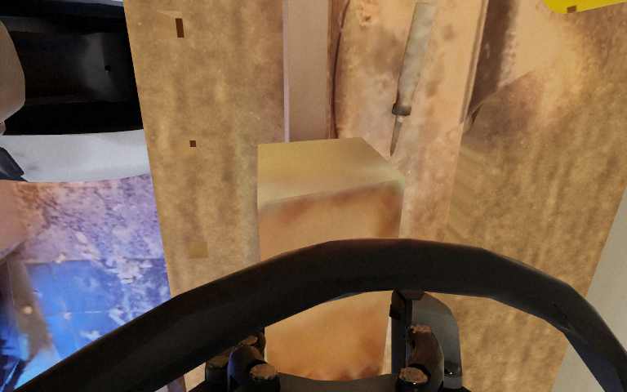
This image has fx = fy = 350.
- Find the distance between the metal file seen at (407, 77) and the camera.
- about 456 mm
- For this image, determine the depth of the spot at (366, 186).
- about 117 mm
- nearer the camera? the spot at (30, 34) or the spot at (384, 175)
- the spot at (384, 175)
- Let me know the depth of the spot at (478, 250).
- about 42 mm
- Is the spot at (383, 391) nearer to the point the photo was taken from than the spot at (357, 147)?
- yep
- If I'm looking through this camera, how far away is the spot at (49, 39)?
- about 835 mm
